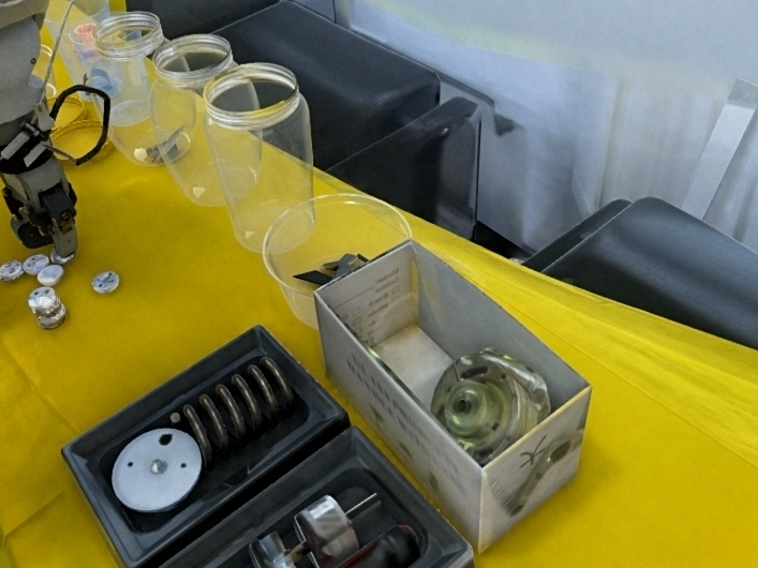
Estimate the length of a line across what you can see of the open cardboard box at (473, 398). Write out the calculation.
Physical size ≈ 21.6 cm
Edge pixels: (360, 265), (554, 493)
Apparent size = √((554 − 360)² + (493 − 265)²) = 299 px
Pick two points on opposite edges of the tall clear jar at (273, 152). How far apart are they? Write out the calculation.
Physical size ≈ 9.6 cm
Edge pixels: (214, 169), (311, 142)
Apparent size = √((311 − 214)² + (169 − 142)²) = 101 px
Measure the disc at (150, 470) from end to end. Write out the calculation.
Physical size ≈ 6.7 cm
Edge pixels: (112, 470), (200, 470)
Apparent size = 200 − 112 = 88 px
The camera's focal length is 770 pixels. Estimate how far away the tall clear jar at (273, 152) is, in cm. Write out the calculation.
Distance from the camera = focal length × physical size ÷ apparent size = 770 × 9.6 ÷ 101 = 73.2 cm
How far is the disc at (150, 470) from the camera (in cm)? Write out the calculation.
Distance from the camera = focal length × physical size ÷ apparent size = 770 × 6.7 ÷ 88 = 58.6 cm
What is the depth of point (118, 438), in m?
0.601
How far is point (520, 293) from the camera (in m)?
0.754
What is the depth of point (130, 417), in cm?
61.1
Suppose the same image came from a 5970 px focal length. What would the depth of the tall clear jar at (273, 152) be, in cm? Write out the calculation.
Distance from the camera = focal length × physical size ÷ apparent size = 5970 × 9.6 ÷ 101 = 567.4 cm
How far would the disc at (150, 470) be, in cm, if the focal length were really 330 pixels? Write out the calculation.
Distance from the camera = focal length × physical size ÷ apparent size = 330 × 6.7 ÷ 88 = 25.1 cm
